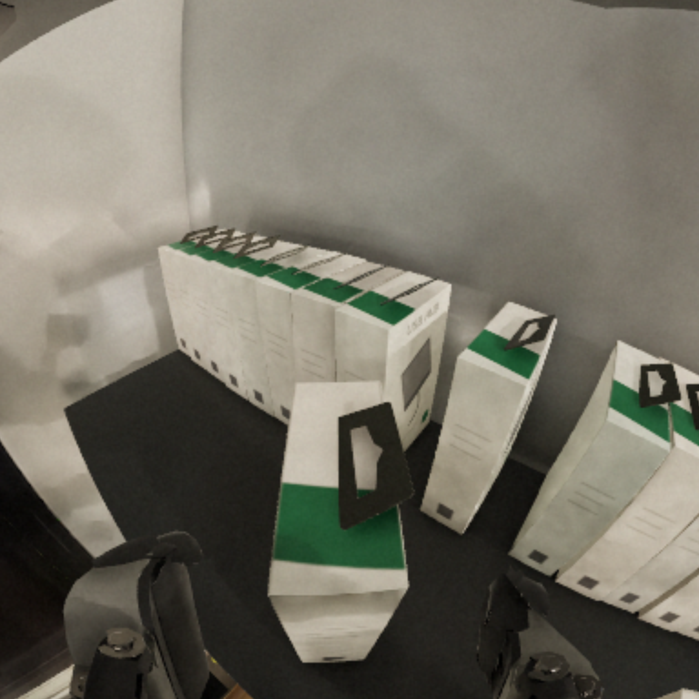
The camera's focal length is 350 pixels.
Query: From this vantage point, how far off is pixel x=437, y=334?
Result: 0.293 m
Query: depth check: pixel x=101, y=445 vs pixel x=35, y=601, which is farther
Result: pixel x=35, y=601
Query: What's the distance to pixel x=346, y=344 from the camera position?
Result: 0.245 m
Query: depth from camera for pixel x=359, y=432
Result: 0.140 m
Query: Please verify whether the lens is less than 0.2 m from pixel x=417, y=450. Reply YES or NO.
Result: NO
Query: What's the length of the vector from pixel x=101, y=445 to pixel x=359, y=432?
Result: 0.335 m
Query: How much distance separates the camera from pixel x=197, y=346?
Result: 0.429 m
